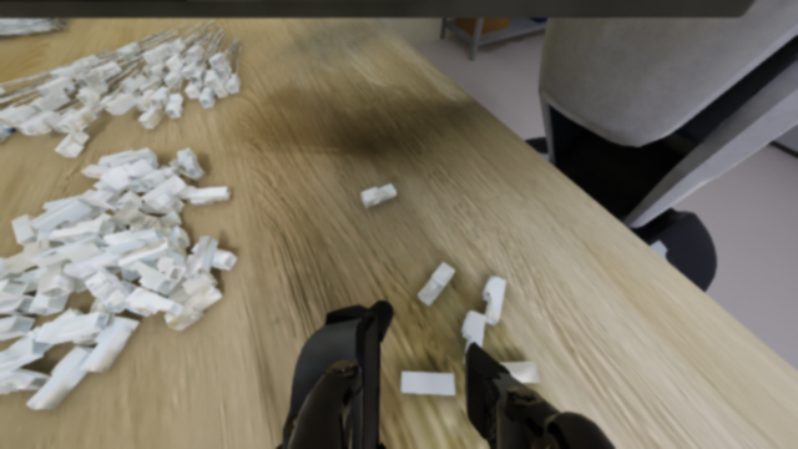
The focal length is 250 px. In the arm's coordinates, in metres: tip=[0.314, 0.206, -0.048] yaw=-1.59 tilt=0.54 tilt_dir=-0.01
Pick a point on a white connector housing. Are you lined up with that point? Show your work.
White connector housing: pixel (79, 272)
Going straight down, the gripper lands at: (421, 364)
Gap right in the image ≈ -0.200 m
Gap up in the image ≈ 0.047 m
Image right, in the arm's axes = (cos(yaw), sin(yaw)) = (cos(-1.59), sin(-1.59)) = (-0.019, -1.000)
Image up, in the arm's axes = (-sin(yaw), cos(yaw)) = (1.000, -0.019)
Move = gap right · image right + gap up · image up = -0.200 · (-0.019, -1.000) + 0.047 · (1.000, -0.019) = (0.051, 0.199) m
New position = tip + move = (0.314, 0.206) + (0.051, 0.199) = (0.365, 0.405) m
Distance to move = √(0.051² + 0.199²) = 0.205 m
Lined up (within 0.02 m)? 0.205 ≥ 0.02, so no
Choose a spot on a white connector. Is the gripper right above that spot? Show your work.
White connector: pixel (129, 175)
Going straight down, the gripper lands at: (421, 364)
Gap right in the image ≈ -0.202 m
Gap up in the image ≈ 0.116 m
Image right, in the arm's axes = (cos(yaw), sin(yaw)) = (cos(-1.59), sin(-1.59)) = (-0.019, -1.000)
Image up, in the arm's axes = (-sin(yaw), cos(yaw)) = (1.000, -0.019)
Move = gap right · image right + gap up · image up = -0.202 · (-0.019, -1.000) + 0.116 · (1.000, -0.019) = (0.120, 0.200) m
New position = tip + move = (0.314, 0.206) + (0.120, 0.200) = (0.434, 0.406) m
Distance to move = √(0.120² + 0.200²) = 0.233 m
Lined up (within 0.02 m)? 0.233 ≥ 0.02, so no
